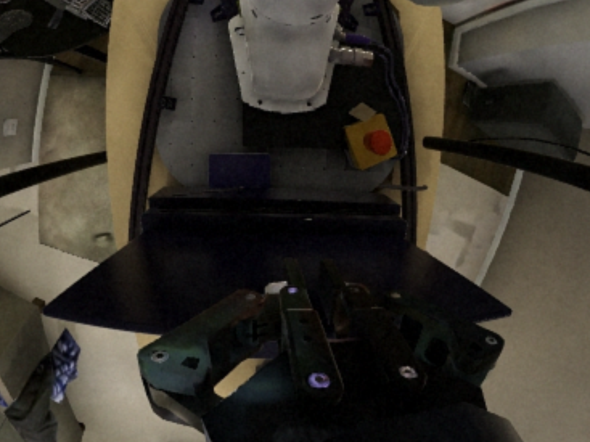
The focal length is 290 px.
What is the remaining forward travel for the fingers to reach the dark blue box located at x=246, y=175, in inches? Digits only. 12.9
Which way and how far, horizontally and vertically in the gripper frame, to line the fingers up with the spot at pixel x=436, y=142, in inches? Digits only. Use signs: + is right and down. [11.7, -4.0]
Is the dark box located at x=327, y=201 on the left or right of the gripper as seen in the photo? right
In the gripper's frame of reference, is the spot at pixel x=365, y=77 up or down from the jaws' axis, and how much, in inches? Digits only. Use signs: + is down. -7.9
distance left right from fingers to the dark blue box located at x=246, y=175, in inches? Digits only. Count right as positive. -2.1
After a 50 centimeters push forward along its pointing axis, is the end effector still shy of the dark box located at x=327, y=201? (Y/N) N
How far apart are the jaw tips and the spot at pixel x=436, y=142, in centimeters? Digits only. 45.0
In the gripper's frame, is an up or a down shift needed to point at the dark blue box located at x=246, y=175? up
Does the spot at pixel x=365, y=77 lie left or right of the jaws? right
